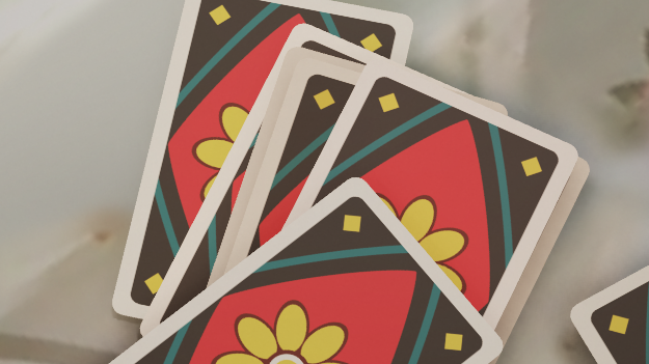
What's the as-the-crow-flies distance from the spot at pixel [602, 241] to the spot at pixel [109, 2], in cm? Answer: ~12.9 centimeters
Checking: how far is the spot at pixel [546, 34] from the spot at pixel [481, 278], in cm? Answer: ~6.4 centimeters
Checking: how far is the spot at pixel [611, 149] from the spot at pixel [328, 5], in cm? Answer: ~7.5 centimeters
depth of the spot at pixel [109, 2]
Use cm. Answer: ~91.5 centimeters
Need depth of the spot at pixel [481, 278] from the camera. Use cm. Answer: ~88.6 centimeters
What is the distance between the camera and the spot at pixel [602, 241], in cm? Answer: ~89.5 centimeters
